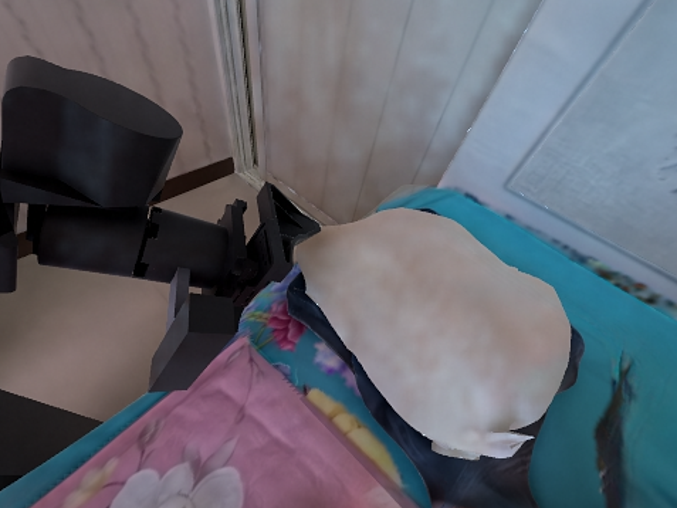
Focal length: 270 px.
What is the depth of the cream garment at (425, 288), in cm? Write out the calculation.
Real size ≈ 23.7 cm
Edges: (368, 217), (533, 422)
Size in pixels = √((533 − 368)² + (422 − 217)²) = 263 px
Distance from the camera = focal length × real size ÷ size in pixels = 270 × 23.7 ÷ 263 = 24.3 cm
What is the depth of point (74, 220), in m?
0.163
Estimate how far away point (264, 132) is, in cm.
103.6
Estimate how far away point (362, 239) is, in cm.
28.7
